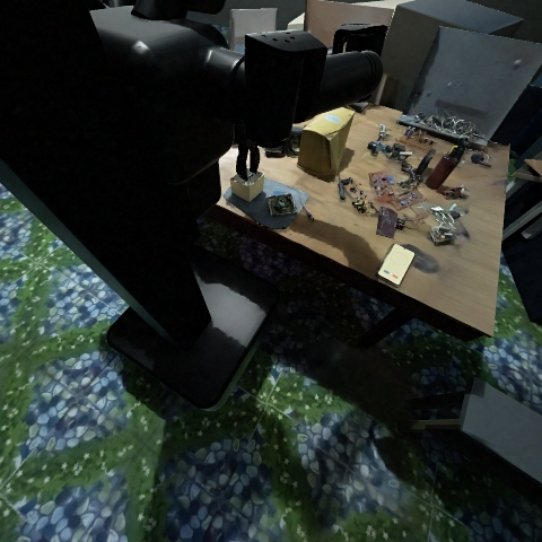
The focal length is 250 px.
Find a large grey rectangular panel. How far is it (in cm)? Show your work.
Position in the image: (483, 70)
Endpoints: (424, 62), (514, 102)
Size in the image = sqrt((514 - 424)^2 + (102 - 62)^2) = 98 px
True size: about 42.1 cm
Depth = focal length * true size / size in the image = 250 * 42.1 / 98 = 107.4 cm
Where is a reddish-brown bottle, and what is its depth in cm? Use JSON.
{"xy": [443, 173], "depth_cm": 95.8}
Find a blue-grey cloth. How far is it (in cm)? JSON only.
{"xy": [259, 207], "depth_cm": 93.0}
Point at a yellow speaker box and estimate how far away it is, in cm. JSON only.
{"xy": [329, 127], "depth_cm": 94.6}
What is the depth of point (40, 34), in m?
0.259
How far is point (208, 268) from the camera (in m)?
1.259
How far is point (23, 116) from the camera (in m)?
0.276
